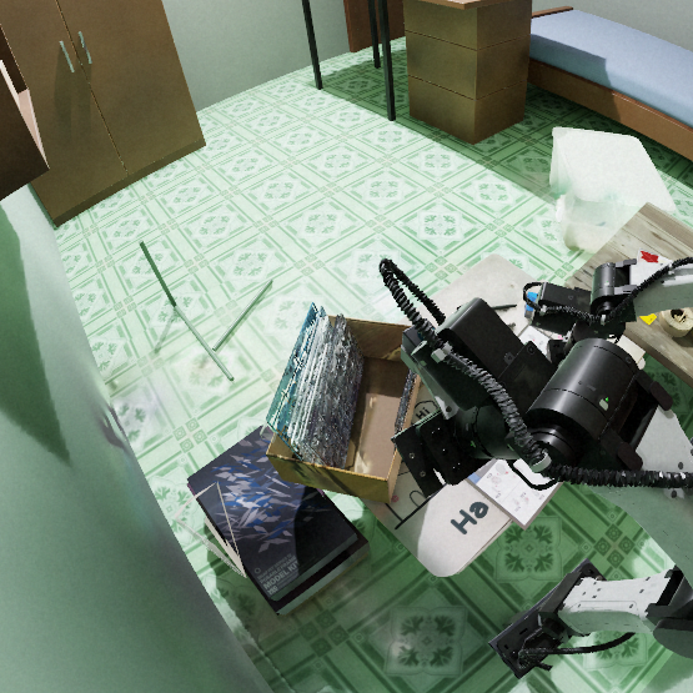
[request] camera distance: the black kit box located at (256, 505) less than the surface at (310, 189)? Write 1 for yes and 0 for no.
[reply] 1
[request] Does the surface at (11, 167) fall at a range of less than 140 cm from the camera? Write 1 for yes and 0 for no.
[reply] 1
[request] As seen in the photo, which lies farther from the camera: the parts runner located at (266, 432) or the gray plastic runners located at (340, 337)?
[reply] gray plastic runners
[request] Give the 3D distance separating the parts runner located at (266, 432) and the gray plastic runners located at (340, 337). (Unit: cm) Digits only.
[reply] 22.3
